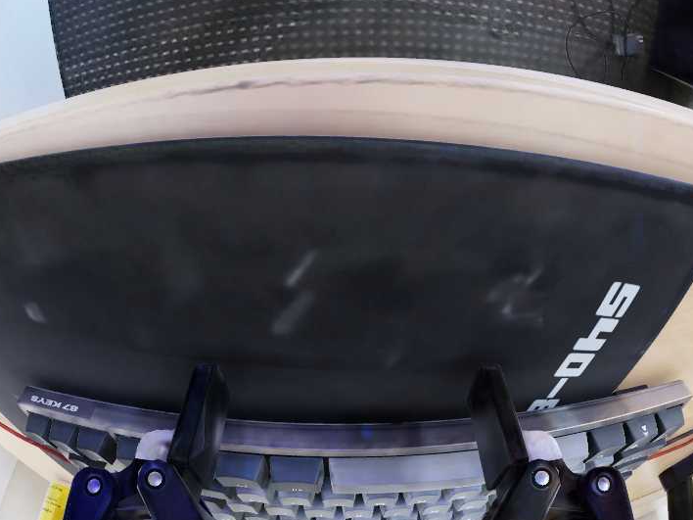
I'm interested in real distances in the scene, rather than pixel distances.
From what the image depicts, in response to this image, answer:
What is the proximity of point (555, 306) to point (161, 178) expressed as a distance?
0.120 m

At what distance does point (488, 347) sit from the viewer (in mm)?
120

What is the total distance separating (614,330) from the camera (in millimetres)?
117

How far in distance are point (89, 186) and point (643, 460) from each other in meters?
0.287

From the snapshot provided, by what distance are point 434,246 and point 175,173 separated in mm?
66

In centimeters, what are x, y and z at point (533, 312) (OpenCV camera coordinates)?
(6.0, 1.7, 11.0)

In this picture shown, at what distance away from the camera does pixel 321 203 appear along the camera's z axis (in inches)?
3.41

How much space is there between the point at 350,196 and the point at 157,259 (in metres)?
0.057

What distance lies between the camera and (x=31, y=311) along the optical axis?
113 millimetres

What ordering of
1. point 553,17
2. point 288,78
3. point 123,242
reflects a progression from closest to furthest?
point 288,78 → point 123,242 → point 553,17

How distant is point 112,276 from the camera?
0.331 feet

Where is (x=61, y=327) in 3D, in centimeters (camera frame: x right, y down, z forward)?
(-11.2, 2.7, 11.7)

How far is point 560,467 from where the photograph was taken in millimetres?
83

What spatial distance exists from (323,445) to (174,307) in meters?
0.076

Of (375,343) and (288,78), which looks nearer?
(288,78)

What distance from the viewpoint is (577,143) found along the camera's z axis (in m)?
0.079

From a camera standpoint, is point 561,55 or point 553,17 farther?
point 561,55

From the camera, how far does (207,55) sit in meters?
0.712

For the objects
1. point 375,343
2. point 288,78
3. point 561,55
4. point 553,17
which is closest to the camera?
point 288,78

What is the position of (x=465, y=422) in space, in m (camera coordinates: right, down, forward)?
(0.049, 0.067, 0.140)

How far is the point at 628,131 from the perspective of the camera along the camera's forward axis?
0.076 m

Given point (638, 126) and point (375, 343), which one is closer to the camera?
point (638, 126)

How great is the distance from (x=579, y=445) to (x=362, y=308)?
122 mm
